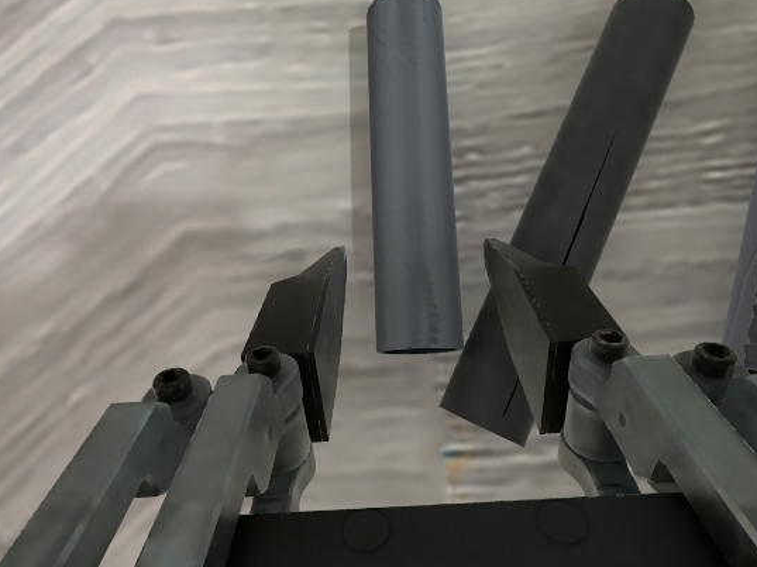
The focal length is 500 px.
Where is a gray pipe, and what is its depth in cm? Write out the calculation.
Position in the image: (581, 154)
Endpoints: (566, 111), (645, 144)
Apparent span = √((645 − 566)² + (144 − 111)²) = 86 px
Real span ≈ 2.7 cm
Distance from the camera = focal length × real span ÷ apparent span = 500 × 2.7 ÷ 86 = 15.7 cm
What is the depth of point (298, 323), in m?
0.091
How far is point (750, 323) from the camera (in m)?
0.149
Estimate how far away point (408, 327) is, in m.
0.147
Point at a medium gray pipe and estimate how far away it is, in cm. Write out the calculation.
Position in the image: (405, 223)
Endpoints: (370, 172), (452, 169)
Apparent span = √((452 − 370)² + (172 − 169)²) = 82 px
Real span ≈ 2.7 cm
Distance from the camera = focal length × real span ÷ apparent span = 500 × 2.7 ÷ 82 = 16.5 cm
